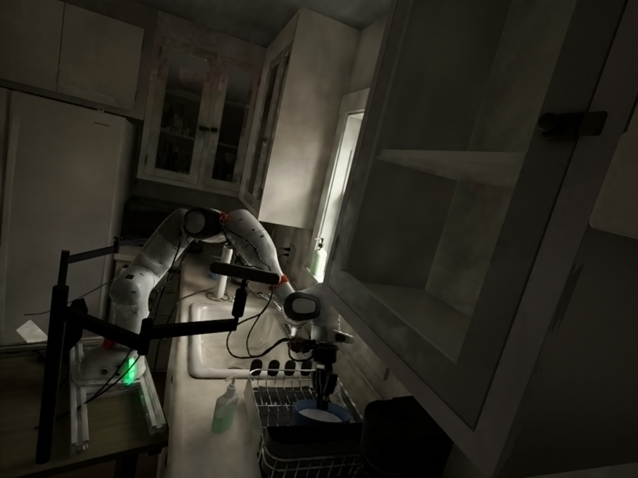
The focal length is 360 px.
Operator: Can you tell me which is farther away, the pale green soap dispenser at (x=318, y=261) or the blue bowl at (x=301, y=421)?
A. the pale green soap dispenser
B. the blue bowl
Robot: A. the pale green soap dispenser
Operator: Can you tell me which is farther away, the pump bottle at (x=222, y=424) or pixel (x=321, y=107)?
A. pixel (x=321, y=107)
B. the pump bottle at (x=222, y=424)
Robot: A. pixel (x=321, y=107)
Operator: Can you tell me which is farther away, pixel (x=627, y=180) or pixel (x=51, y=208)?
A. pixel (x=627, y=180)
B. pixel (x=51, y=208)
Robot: B. pixel (x=51, y=208)
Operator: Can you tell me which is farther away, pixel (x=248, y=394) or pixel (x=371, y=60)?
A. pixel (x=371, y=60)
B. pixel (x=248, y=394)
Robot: A. pixel (x=371, y=60)
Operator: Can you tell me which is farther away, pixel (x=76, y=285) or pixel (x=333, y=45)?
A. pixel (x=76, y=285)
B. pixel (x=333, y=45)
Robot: A. pixel (x=76, y=285)
